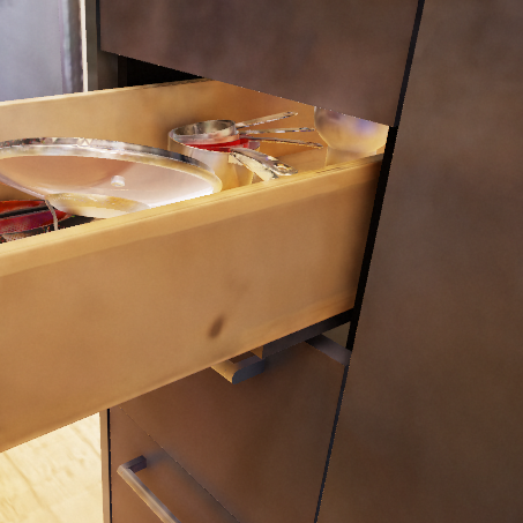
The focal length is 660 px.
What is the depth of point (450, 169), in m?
0.34
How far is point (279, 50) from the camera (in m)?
0.41
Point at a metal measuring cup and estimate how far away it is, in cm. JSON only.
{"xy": [268, 162], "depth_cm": 52.0}
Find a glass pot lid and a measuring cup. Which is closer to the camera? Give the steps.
Glass pot lid: at (66, 170), depth ≈ 40.4 cm
Measuring cup: at (208, 127), depth ≈ 61.7 cm
Comparison: 40.4 < 61.7
Answer: glass pot lid
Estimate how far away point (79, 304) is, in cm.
31.6
